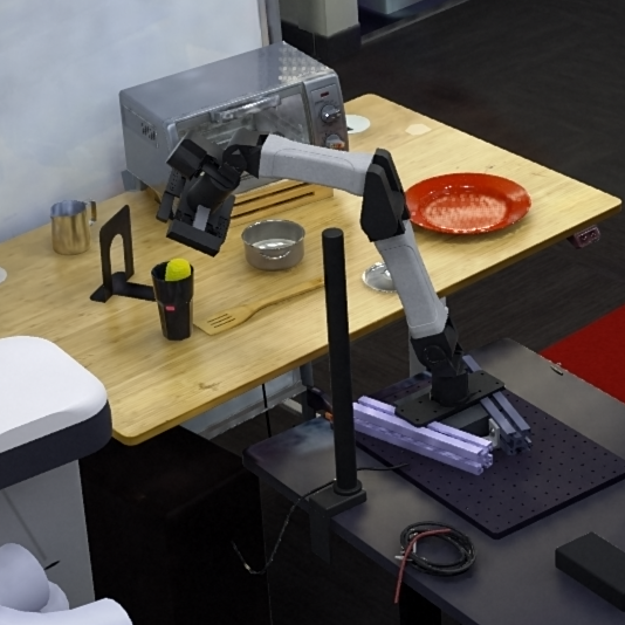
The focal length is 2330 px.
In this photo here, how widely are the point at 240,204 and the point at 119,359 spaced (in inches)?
24.44

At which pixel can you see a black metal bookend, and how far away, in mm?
[108,234], 4273 mm

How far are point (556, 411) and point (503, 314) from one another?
180.5 cm

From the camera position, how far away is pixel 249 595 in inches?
175.55

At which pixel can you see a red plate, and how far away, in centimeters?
(464,197), 461.3 centimeters

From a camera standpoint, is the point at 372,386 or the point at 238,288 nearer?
the point at 238,288

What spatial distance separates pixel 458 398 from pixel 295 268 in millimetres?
543

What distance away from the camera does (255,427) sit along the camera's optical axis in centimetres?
548.5

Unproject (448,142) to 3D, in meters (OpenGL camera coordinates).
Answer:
(0.283, 0.353, -4.838)

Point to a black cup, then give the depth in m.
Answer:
[173, 304], 4.131 m

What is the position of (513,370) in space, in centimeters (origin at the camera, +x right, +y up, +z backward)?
(36.3, -10.5, -421.9)

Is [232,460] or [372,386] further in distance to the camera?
[372,386]

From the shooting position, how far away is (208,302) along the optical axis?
4.297 metres

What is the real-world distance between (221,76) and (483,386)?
928 mm

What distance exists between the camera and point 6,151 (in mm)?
4538

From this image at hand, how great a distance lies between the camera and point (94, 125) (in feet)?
15.314

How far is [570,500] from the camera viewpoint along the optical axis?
12.552 feet

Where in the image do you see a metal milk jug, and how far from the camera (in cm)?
[68,231], 445.7 cm

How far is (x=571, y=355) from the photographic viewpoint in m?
5.687

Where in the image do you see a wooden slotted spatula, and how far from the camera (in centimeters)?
(227, 320), 422.5 centimeters

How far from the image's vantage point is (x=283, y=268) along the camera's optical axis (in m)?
4.378

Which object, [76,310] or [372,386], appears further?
[372,386]

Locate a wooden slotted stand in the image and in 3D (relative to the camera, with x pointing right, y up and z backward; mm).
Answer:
(268, 210), at (-86, 201, -4578)
